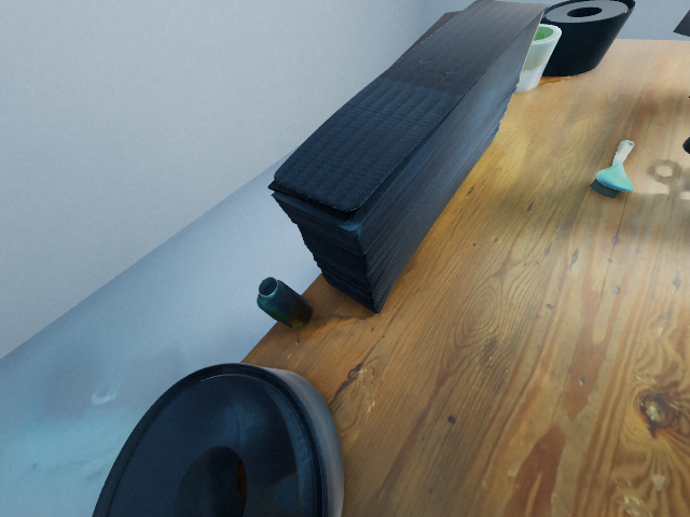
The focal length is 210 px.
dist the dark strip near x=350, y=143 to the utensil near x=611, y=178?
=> about 410 millimetres
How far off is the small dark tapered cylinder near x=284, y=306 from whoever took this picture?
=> about 256 millimetres
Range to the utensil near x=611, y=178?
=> about 317 millimetres
